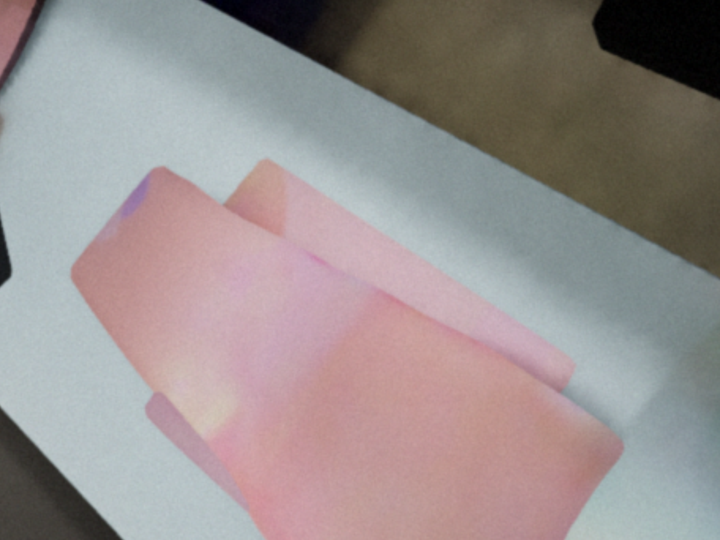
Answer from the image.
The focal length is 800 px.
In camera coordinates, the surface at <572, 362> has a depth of 40.5 centimeters.
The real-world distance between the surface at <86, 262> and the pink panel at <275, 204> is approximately 15.1 centimeters.
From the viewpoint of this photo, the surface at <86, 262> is 56.6 centimeters away.
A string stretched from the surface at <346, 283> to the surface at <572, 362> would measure 14.0 centimeters.
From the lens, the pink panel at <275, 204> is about 51.1 centimeters away.
